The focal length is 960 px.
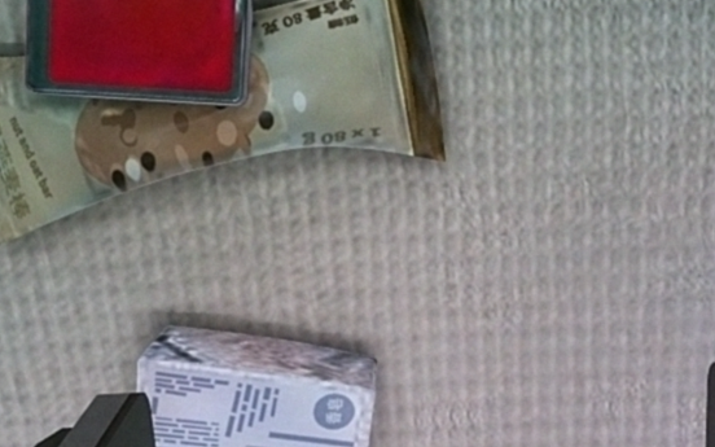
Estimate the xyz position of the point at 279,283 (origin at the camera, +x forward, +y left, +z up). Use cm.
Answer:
(41.2, 3.3, -2.5)

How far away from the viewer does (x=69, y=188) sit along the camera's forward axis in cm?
37.4

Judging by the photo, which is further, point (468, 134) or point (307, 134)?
point (468, 134)

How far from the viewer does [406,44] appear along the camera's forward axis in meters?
0.371

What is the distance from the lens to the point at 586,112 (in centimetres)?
39.1

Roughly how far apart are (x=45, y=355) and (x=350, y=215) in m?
0.147

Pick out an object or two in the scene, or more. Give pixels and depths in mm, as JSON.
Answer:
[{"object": "beige snack packet", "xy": [319, 65], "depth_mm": 356}, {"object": "small white box", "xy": [191, 380], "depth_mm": 387}]

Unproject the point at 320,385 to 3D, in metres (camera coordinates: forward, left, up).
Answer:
(0.389, 0.015, -0.066)

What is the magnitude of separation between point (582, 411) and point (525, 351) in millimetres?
40

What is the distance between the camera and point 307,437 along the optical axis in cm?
39.5

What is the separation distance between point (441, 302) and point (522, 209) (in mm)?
53

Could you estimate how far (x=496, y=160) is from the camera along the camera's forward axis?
39.6 cm

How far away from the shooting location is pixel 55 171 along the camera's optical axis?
37.0 cm

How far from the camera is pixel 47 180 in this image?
373mm

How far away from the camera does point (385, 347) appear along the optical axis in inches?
16.54

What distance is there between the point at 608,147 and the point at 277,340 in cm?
16.2

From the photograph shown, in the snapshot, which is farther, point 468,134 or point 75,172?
point 468,134
